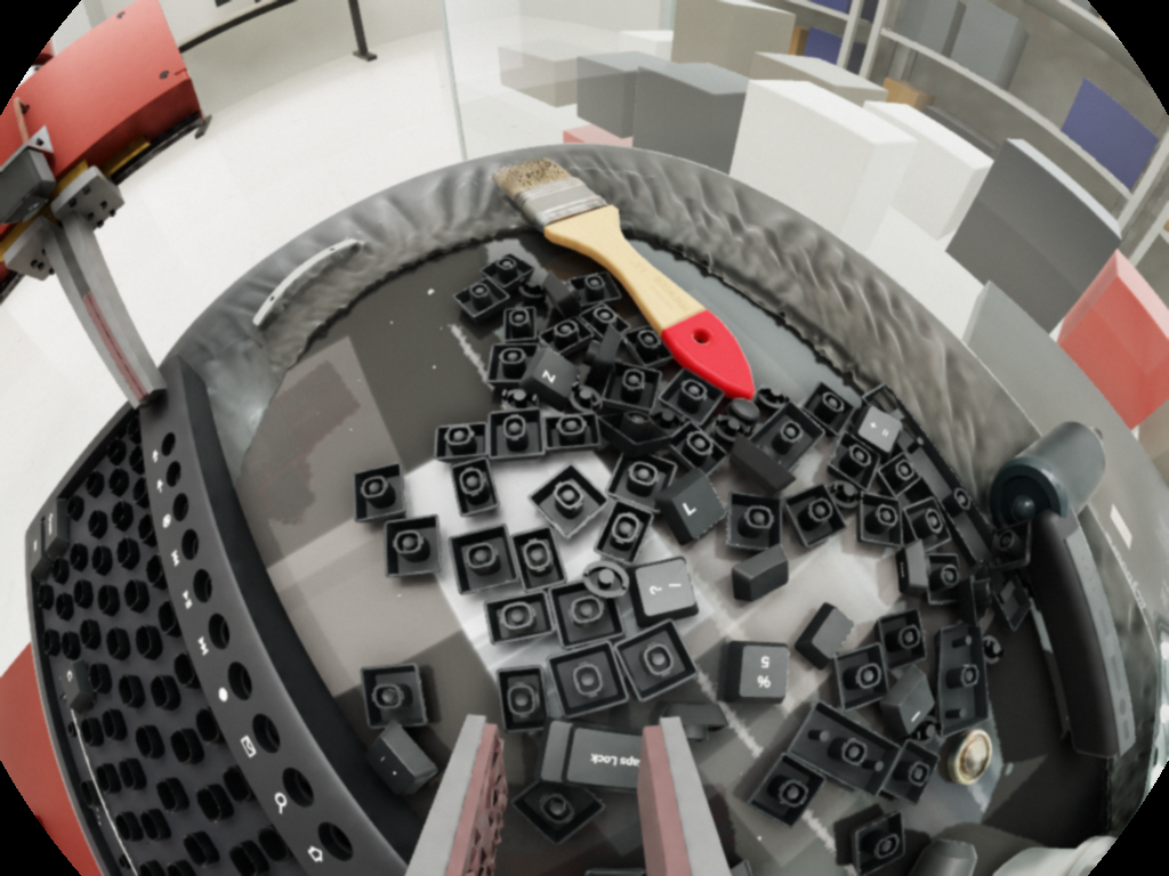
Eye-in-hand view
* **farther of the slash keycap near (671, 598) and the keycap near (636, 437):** The keycap
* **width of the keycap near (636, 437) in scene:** 1.9 centimeters
